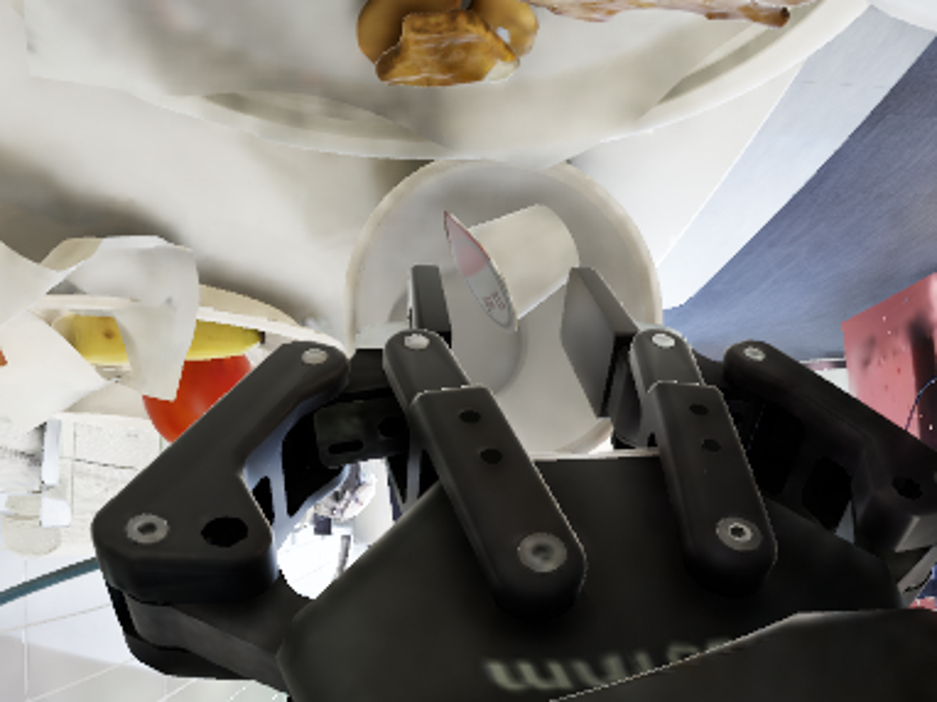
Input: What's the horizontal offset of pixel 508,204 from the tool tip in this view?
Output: right by 1.1 cm
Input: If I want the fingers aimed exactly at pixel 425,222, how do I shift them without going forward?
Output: left by 1.6 cm, up by 0.4 cm
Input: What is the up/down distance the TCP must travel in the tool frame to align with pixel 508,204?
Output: up by 1.0 cm
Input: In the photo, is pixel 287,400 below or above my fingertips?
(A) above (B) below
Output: (B) below
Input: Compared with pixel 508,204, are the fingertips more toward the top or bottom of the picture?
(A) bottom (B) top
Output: (A) bottom
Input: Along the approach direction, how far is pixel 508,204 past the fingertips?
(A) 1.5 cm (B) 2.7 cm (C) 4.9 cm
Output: (C) 4.9 cm
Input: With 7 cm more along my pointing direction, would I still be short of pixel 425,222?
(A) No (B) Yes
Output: (A) No
